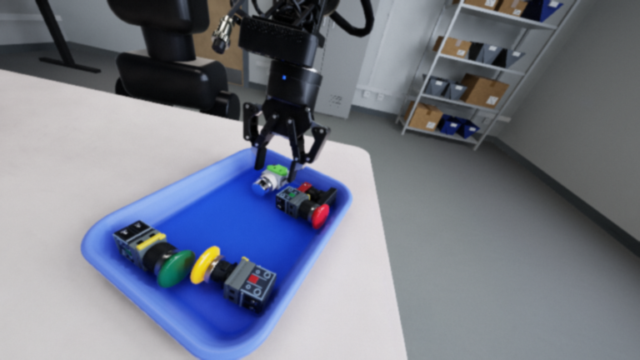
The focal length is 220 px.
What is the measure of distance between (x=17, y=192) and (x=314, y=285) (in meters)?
0.400

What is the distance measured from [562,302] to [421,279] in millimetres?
835

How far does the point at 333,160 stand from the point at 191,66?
0.503 m

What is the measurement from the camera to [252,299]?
0.203m

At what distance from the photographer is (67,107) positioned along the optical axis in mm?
462

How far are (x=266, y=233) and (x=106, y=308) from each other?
0.164m

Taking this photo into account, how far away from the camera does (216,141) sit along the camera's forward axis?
467 millimetres

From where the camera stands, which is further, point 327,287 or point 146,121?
point 146,121

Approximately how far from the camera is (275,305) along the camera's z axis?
7.87 inches

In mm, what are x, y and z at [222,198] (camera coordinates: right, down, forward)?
(-150, 29, 333)

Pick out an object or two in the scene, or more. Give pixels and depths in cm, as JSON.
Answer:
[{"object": "push button switch", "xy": [241, 288], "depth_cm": 20.5}]

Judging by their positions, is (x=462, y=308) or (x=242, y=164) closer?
(x=242, y=164)

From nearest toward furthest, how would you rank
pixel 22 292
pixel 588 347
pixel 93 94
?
pixel 22 292, pixel 93 94, pixel 588 347

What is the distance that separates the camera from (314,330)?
21.9 centimetres

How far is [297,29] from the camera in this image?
218 millimetres

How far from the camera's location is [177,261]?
20.9cm

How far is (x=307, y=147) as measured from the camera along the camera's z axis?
0.520 meters

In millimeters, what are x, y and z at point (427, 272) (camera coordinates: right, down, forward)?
(594, 511, 1194)
